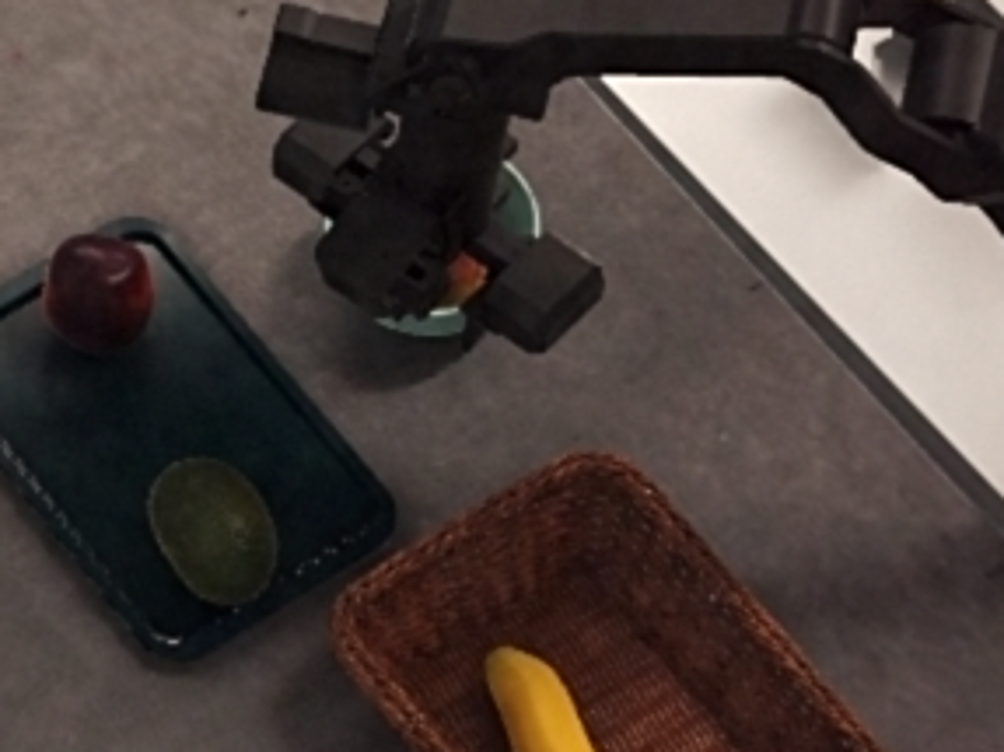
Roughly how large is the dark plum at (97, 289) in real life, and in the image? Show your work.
Physical span ≈ 6.6 cm
Edge pixels: (97, 234), (97, 352)
Span in pixels = 352 - 234 = 118 px
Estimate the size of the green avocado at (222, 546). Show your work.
Physical span ≈ 8.3 cm
Edge pixels: (181, 462), (248, 597)
Span in pixels = √((248 - 181)² + (597 - 462)²) = 151 px
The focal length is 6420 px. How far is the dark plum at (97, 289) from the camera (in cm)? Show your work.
Distance from the camera = focal length × physical span / span in pixels = 6420 × 6.6 / 118 = 359.1 cm
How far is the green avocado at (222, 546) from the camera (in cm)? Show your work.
Distance from the camera = focal length × physical span / span in pixels = 6420 × 8.3 / 151 = 352.9 cm
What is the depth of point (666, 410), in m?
3.57
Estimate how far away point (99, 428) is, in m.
3.59
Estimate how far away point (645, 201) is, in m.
3.65
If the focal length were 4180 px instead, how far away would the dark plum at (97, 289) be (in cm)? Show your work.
Distance from the camera = focal length × physical span / span in pixels = 4180 × 6.6 / 118 = 233.8 cm
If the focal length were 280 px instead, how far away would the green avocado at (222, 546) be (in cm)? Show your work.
Distance from the camera = focal length × physical span / span in pixels = 280 × 8.3 / 151 = 15.4 cm
